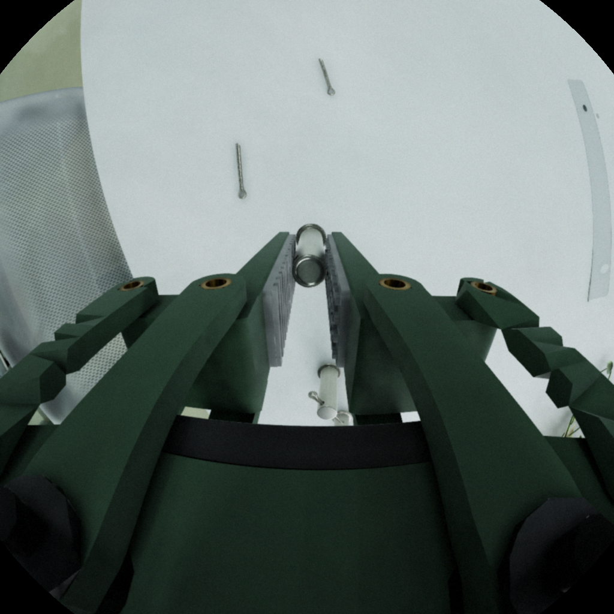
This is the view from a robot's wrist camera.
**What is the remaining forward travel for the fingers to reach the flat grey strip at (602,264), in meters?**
0.092

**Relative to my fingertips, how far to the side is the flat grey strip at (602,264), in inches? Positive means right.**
15.6

